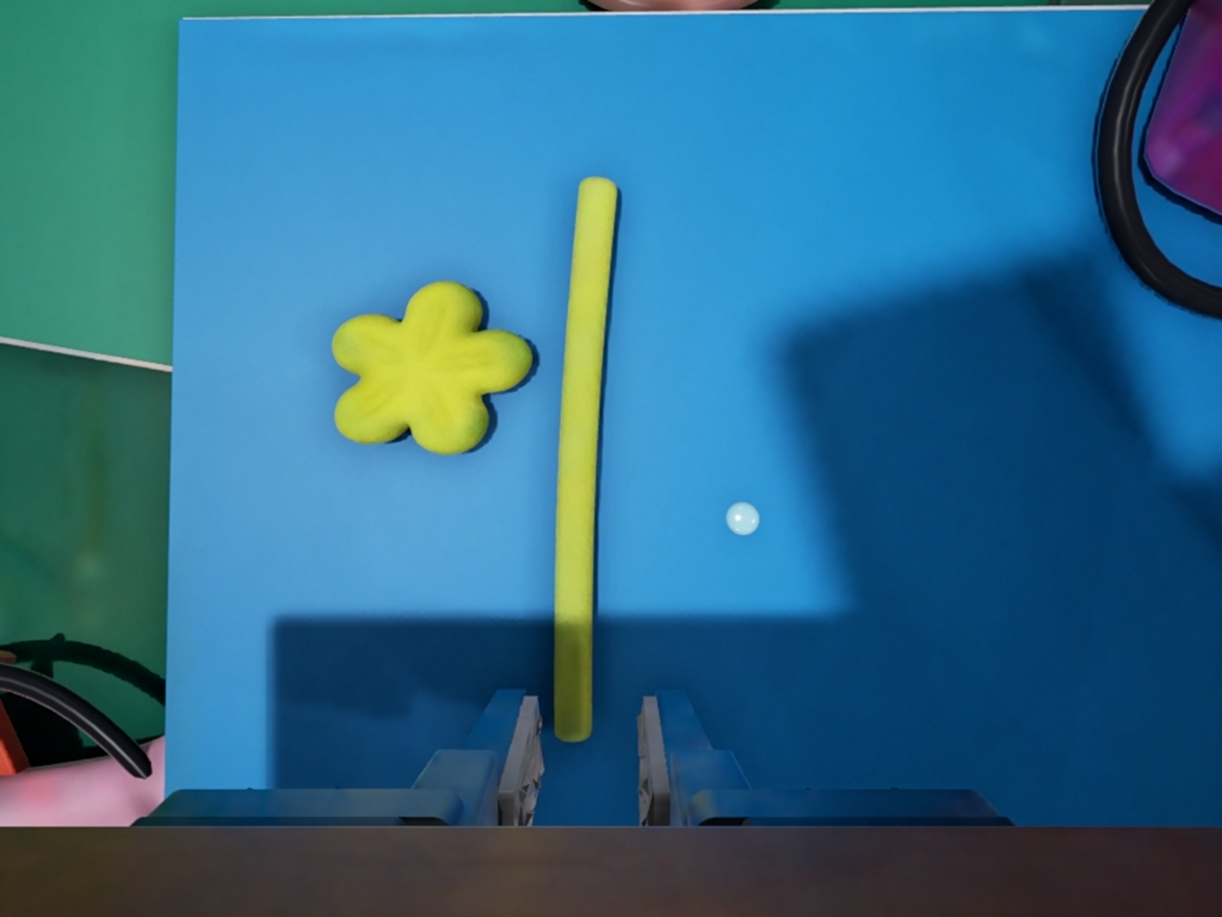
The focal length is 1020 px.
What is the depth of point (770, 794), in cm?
9.2
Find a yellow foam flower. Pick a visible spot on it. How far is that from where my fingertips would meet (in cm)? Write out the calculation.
Where the fingertips would meet: pixel (590, 741), depth ≈ 16.0 cm
Yellow foam flower: pixel (442, 393), depth ≈ 17.0 cm
Forward = object depth - fingertip depth = 17.0 - 16.0 = 1.0 cm
Right of the fingertips ≈ -2.5 cm
Down from the fingertips ≈ -5.5 cm
Distance = √(forward² + right² + down²) = √(1.0² + (-2.5)² + (-5.5)²) = 6.1 cm
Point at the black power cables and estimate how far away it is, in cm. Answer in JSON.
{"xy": [86, 722], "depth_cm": 18.5}
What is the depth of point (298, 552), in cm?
18.0
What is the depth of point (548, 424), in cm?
18.0
